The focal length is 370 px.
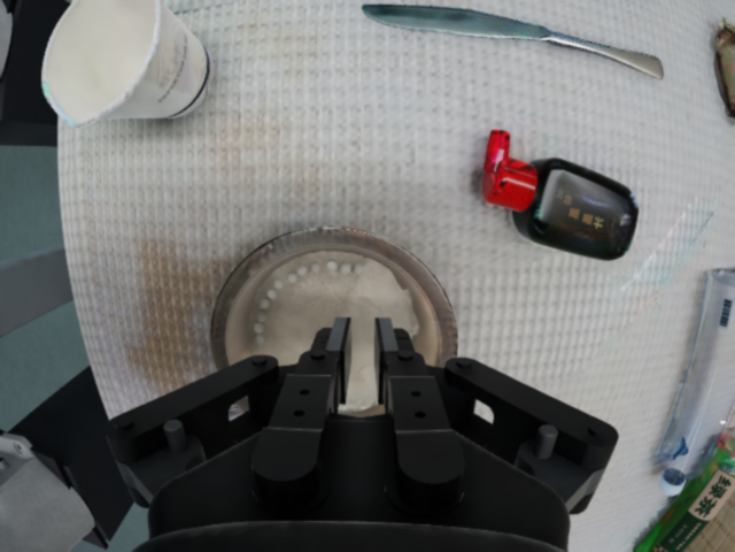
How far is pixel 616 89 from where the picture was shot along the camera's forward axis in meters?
0.19

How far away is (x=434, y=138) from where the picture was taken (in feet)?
0.65

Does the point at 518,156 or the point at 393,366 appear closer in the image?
the point at 393,366

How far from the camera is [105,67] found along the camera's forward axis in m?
0.15

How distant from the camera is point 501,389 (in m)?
0.10

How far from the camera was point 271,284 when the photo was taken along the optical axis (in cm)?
20.1

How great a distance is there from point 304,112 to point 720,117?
0.34m

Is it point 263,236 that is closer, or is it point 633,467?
point 263,236

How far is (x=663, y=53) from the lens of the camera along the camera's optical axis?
178 millimetres

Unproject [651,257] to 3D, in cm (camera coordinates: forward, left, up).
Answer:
(21.7, -21.3, 1.4)

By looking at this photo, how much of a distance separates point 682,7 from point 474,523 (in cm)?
38.0

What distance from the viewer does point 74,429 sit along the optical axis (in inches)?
13.13

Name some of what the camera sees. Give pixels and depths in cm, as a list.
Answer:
- white paper cup [155,66]: 12.1 cm
- silver metal knife [380,14]: 17.8 cm
- metal bowl [250,271]: 17.9 cm
- black bottle [565,194]: 17.2 cm

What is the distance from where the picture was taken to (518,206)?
0.608ft

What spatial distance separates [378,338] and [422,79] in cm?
15.0

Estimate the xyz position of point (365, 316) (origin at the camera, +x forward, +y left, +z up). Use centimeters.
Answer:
(20.6, 0.1, -2.3)

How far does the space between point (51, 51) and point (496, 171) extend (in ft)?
0.79

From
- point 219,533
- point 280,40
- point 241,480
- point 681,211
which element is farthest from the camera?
point 681,211
